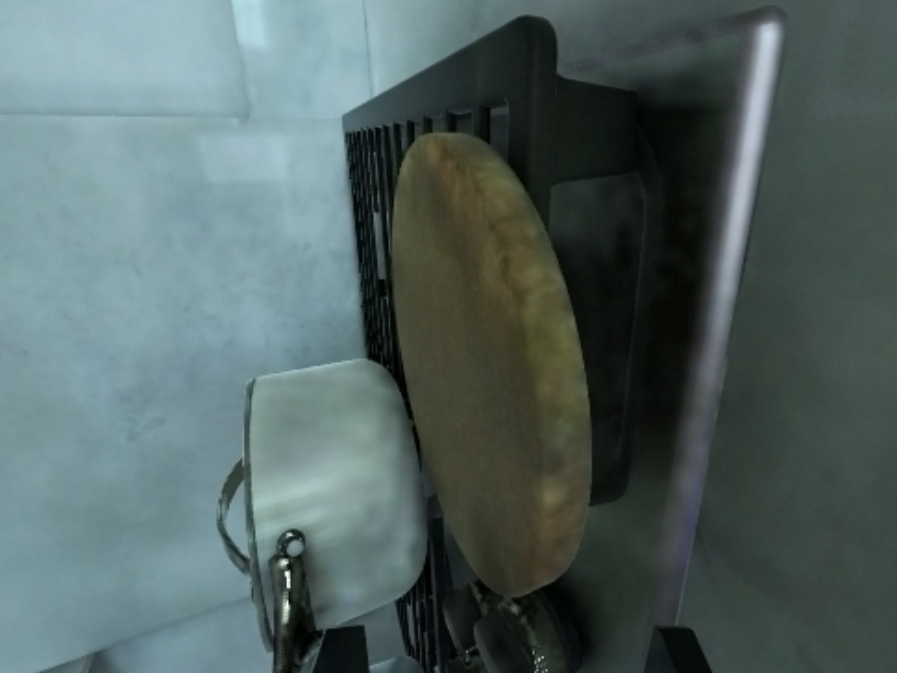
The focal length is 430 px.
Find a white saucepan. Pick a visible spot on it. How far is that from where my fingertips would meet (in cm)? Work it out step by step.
Where the fingertips would meet: pixel (506, 634), depth ≈ 8.9 cm
White saucepan: pixel (324, 566), depth ≈ 27.2 cm
Ahead = object depth − fingertip depth = 27.2 − 8.9 = 18.3 cm
Right of the fingertips ≈ -10.6 cm
Down from the fingertips ≈ 11.0 cm
Total distance = √(ahead² + right² + down²) = √(18.3² + (-10.6)² + 11.0²) = 23.8 cm
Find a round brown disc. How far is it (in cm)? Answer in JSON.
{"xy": [459, 291], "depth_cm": 14.2}
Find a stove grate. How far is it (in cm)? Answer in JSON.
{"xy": [603, 122], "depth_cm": 12.7}
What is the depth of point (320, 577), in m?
0.272
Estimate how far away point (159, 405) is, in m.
0.583
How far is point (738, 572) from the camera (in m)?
0.127
